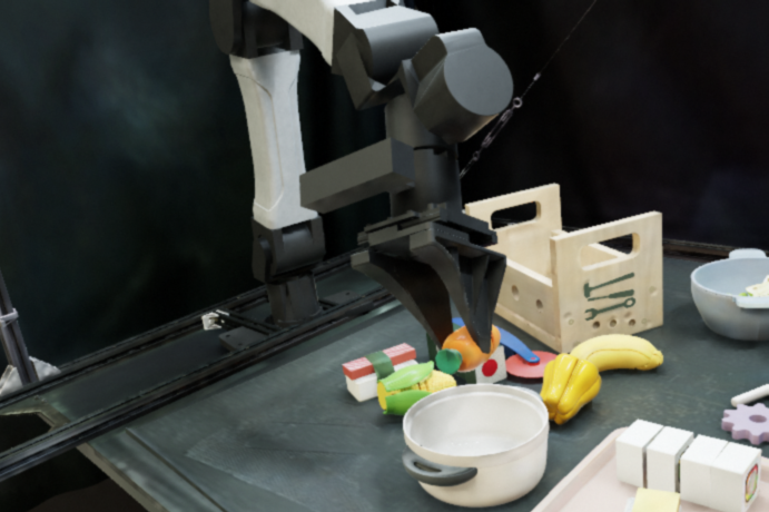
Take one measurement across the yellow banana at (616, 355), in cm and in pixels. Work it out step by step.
Actual size ≈ 3.3 cm
Edge pixels: (616, 335), (616, 368)
Apparent size = 368 − 335 = 33 px
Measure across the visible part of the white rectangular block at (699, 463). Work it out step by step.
Actual size ≈ 5.1 cm
Edge pixels: (689, 501), (708, 436)
Apparent size = √((708 − 689)² + (501 − 436)²) = 68 px
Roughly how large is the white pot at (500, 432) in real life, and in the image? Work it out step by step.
Actual size ≈ 10.8 cm
Edge pixels: (407, 445), (547, 445)
Apparent size = 547 − 407 = 140 px
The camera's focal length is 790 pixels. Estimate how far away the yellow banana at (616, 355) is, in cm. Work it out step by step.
Distance from the camera = focal length × actual size ÷ apparent size = 790 × 3.3 ÷ 33 = 79.0 cm
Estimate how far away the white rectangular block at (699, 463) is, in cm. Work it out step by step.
Distance from the camera = focal length × actual size ÷ apparent size = 790 × 5.1 ÷ 68 = 59.2 cm
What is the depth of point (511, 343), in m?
0.849
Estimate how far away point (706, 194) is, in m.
1.008
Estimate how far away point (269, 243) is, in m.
0.932
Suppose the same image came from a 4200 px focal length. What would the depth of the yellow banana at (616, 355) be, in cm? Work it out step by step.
Distance from the camera = focal length × actual size ÷ apparent size = 4200 × 3.3 ÷ 33 = 420.0 cm
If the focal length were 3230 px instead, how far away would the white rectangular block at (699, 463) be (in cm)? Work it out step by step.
Distance from the camera = focal length × actual size ÷ apparent size = 3230 × 5.1 ÷ 68 = 242.2 cm
